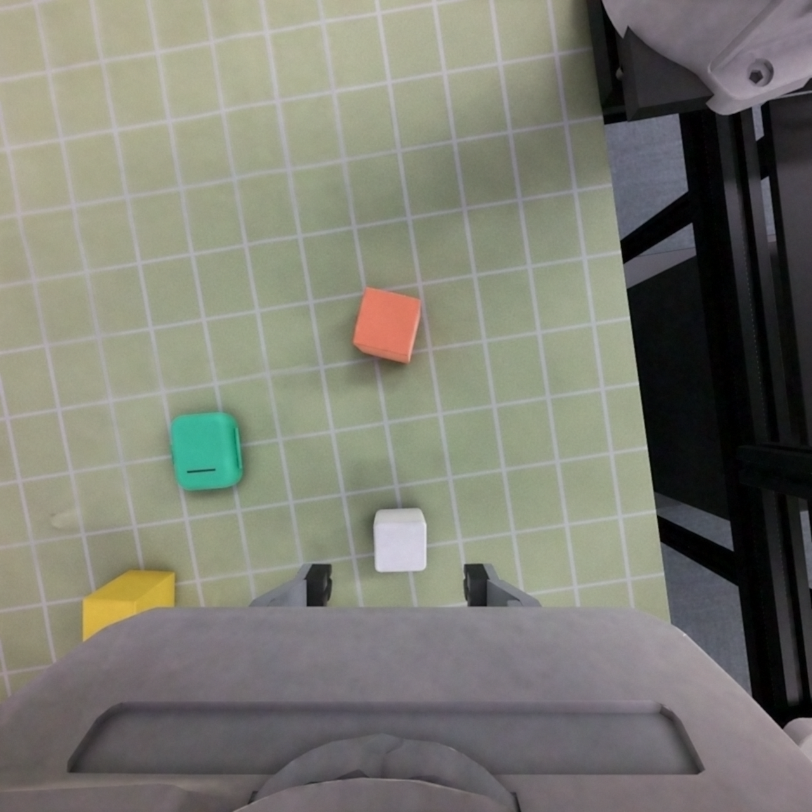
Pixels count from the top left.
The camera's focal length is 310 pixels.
[INFO] required jaw opening for the white block seen at (405, 537) (millimetres): 33
[INFO] true width of the orange block seen at (393, 332) (millimetres): 38
